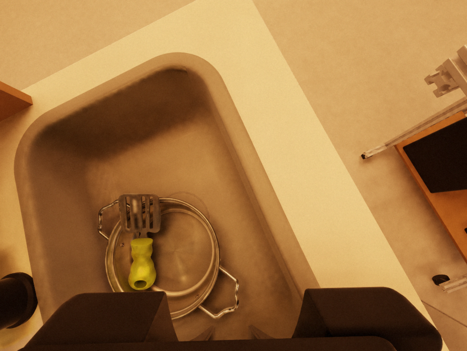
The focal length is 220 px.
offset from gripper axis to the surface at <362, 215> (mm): right: 82, up: 67
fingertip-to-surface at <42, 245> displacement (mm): left: 139, up: 36, forward: 41
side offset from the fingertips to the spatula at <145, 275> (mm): left: 74
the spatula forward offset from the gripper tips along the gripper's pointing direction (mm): 60
